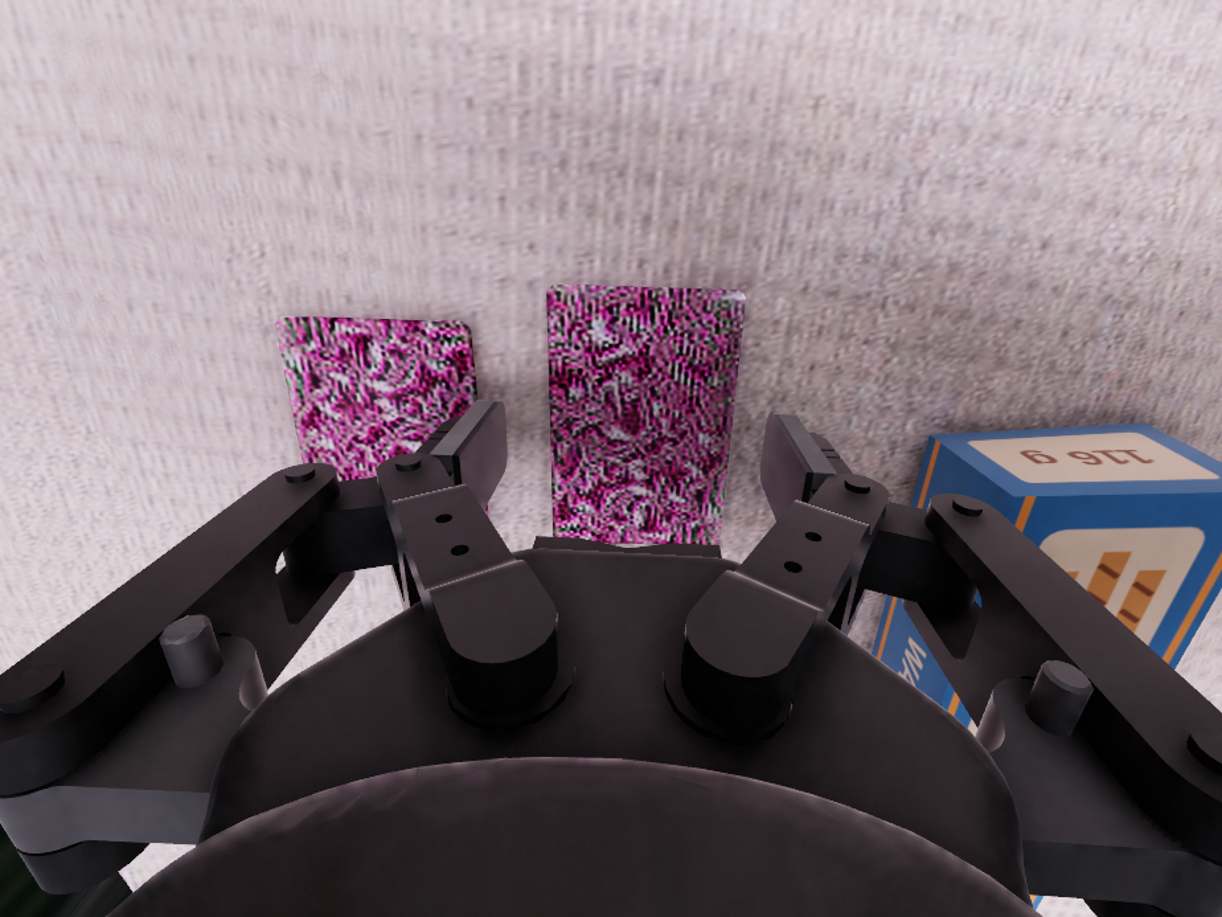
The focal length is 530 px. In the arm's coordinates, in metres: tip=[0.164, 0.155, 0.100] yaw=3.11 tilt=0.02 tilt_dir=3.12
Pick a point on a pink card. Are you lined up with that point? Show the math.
Pink card: at (636, 380)
Going straight down, the gripper lands at: (635, 418)
Gap right in the picture: about 0.001 m
Gap up in the picture: about 0.012 m
Picture right, in the arm's axes = (cos(yaw), sin(yaw)) = (cos(3.11), sin(3.11)) = (-1.000, 0.032)
Picture up, in the arm's axes = (-sin(yaw), cos(yaw)) = (-0.032, -1.000)
Move = gap right * picture right + gap up * picture up = 0.001 * (-1.000, 0.032) + 0.012 * (-0.032, -1.000) = (-0.001, -0.012) m
New position = tip + move = (0.164, 0.155) + (-0.001, -0.012) = (0.163, 0.143) m
Distance to move = sqrt((-0.001)^2 + (-0.012)^2) = 0.012 m
Lined up (within 0.02 m)? 0.012 < 0.02, so yes
